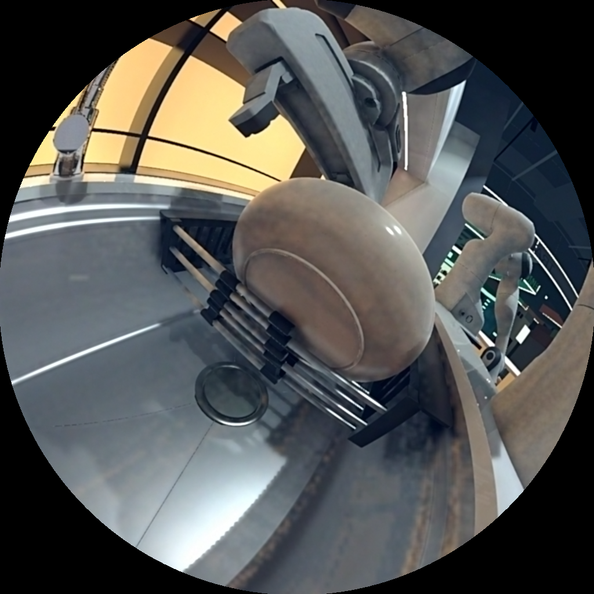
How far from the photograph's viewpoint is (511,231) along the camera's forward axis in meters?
0.298

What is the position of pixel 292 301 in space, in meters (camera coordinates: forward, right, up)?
(0.145, -0.003, -0.003)

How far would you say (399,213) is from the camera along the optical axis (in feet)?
5.018

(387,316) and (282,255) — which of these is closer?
(387,316)

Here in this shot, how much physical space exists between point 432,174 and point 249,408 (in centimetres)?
202.4

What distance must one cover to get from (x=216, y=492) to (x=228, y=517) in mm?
36

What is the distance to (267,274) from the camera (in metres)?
0.146

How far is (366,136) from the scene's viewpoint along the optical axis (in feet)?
0.441

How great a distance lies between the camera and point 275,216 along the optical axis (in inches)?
4.44

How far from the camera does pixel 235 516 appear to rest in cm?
12.7

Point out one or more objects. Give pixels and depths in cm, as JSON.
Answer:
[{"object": "dish rack", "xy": [386, 402], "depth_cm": 18.7}, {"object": "drain strainer lid", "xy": [228, 390], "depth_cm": 27.8}]

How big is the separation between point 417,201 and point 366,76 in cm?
177.8

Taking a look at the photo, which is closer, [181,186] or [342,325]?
[342,325]

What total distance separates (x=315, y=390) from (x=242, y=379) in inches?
7.30

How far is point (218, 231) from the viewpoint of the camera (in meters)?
0.320

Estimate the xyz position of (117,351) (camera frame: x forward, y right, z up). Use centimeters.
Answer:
(22.0, -27.3, -8.3)

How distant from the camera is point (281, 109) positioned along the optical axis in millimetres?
97

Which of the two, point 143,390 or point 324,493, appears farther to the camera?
point 143,390
